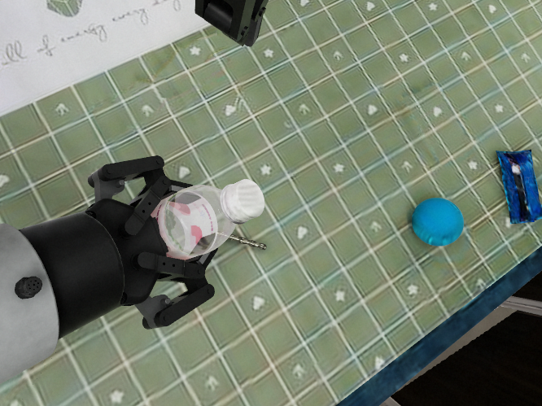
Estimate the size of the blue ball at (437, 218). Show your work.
Real span ≈ 6.5 cm
Edges: (437, 197), (437, 246)
Apparent span = 246 - 197 = 49 px
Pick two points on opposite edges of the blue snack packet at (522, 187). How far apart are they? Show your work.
Real span ≈ 10.9 cm
Edges: (515, 151), (530, 221)
Apparent span = sqrt((530 - 515)^2 + (221 - 151)^2) = 72 px
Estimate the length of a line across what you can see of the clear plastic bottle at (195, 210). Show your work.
Real span ≈ 5.6 cm
Edges: (187, 188), (211, 250)
Apparent span = sqrt((211 - 187)^2 + (250 - 188)^2) = 66 px
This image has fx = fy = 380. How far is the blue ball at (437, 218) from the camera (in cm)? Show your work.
Depth = focal length * real span / apparent span = 380 * 6.5 / 49 = 50.4 cm
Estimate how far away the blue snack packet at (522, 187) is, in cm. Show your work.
Depth = focal length * real span / apparent span = 380 * 10.9 / 72 = 57.5 cm
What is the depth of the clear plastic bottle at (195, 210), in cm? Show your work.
Depth = focal length * real span / apparent span = 380 * 5.6 / 66 = 32.2 cm
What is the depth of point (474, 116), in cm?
59.8
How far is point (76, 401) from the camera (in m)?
0.435
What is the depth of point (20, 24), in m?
0.506
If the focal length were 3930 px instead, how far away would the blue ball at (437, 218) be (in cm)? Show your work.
Depth = focal length * real span / apparent span = 3930 * 6.5 / 49 = 521.3 cm
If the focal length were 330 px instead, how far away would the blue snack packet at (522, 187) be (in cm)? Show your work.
Depth = focal length * real span / apparent span = 330 * 10.9 / 72 = 50.0 cm
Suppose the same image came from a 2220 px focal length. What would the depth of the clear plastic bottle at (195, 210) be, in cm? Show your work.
Depth = focal length * real span / apparent span = 2220 * 5.6 / 66 = 188.4 cm
